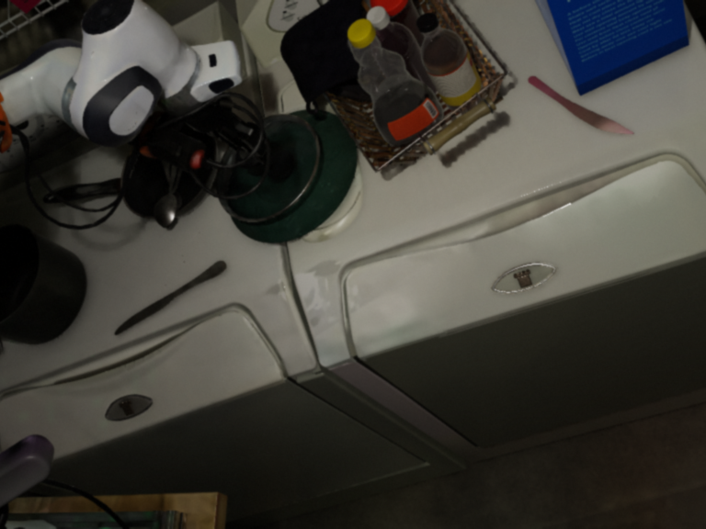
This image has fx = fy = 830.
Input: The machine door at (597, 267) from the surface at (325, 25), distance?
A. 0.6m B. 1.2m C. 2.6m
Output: A
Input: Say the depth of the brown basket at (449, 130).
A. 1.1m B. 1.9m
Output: A
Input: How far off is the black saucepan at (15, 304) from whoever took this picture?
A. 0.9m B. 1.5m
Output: B
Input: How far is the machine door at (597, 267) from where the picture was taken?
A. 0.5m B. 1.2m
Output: B
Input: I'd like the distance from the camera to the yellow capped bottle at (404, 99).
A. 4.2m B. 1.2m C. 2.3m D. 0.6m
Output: B
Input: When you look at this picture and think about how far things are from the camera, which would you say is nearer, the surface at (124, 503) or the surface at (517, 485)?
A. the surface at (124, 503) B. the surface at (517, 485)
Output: A
